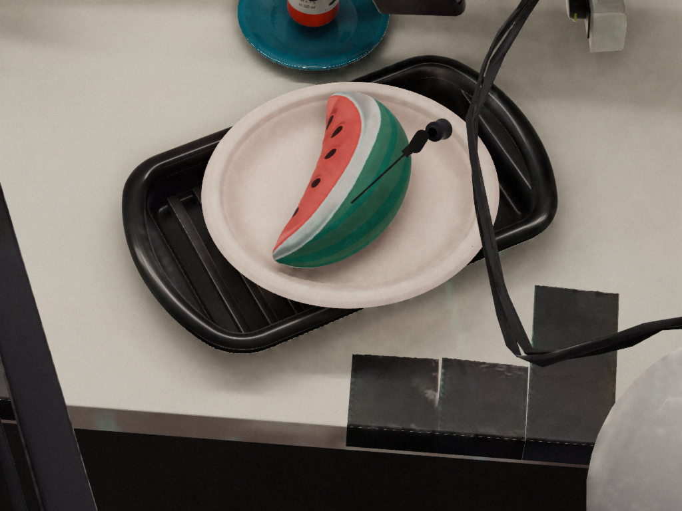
Tell me how far into the scene pixel (44,20) sits, measured from the camera. About 1.38 metres from the camera.
How big is the depth gap between pixel (585,179) and pixel (18,381)? Roughly 0.54 metres farther from the camera.
Quick one: depth of pixel (86,333)? 1.25 metres, roughly.
Give me the depth of pixel (12,422). Depth: 1.24 metres.
